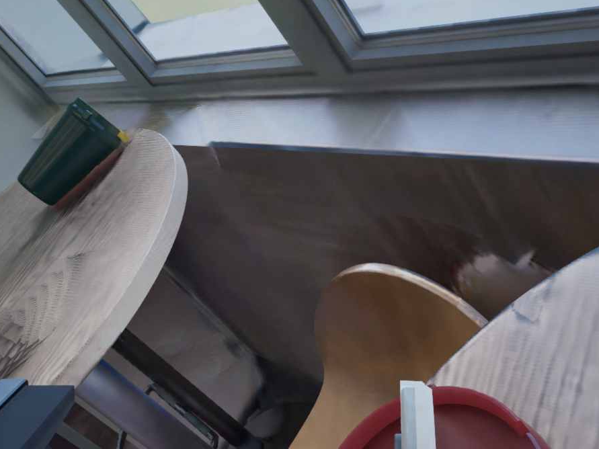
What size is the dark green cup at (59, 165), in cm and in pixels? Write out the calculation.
True span ≈ 11.4 cm
Edges: (35, 196), (90, 129)
Apparent span = sqrt((90 - 35)^2 + (196 - 129)^2) = 87 px
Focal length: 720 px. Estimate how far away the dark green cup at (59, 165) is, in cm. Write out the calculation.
Depth = focal length * true span / apparent span = 720 * 11.4 / 87 = 94.3 cm
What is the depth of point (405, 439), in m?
0.202
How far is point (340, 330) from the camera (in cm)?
83.0
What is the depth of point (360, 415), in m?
0.845
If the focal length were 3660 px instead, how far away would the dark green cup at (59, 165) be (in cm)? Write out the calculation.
Depth = focal length * true span / apparent span = 3660 * 11.4 / 87 = 479.6 cm
